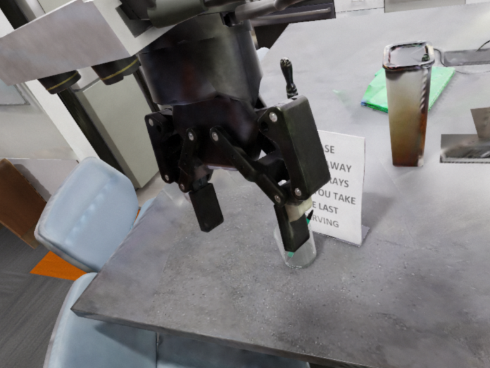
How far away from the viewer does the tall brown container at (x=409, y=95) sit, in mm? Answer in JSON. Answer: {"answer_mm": 854}
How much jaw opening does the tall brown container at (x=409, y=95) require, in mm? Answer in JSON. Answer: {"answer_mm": 89}
